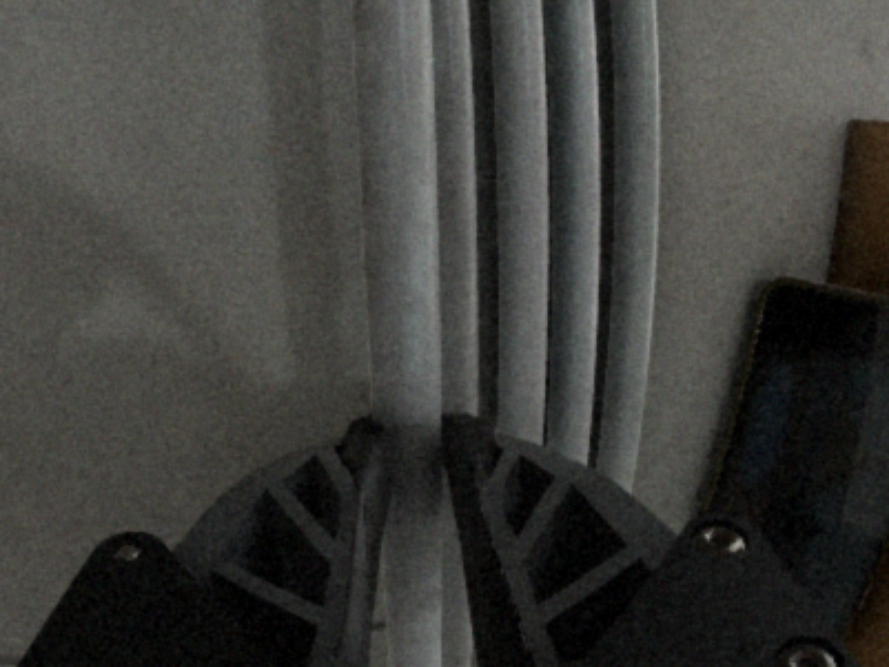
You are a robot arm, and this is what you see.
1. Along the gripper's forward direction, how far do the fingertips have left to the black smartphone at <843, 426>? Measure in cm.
4.3 centimeters
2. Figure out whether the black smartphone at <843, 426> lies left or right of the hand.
right
